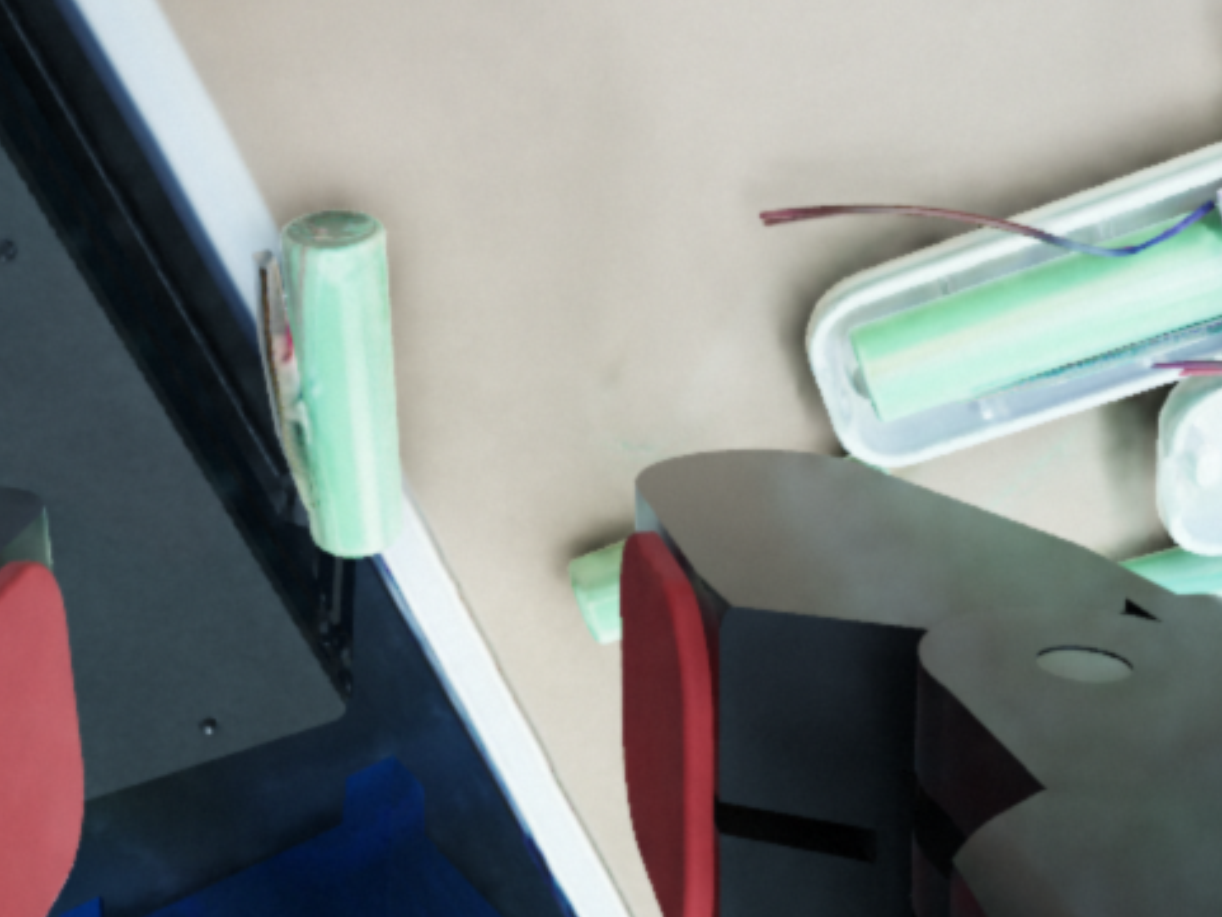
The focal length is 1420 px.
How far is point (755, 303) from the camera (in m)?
0.200
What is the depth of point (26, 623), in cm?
13.5
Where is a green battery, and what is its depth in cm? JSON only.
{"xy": [339, 267], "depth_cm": 18.1}
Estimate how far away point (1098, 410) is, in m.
0.211
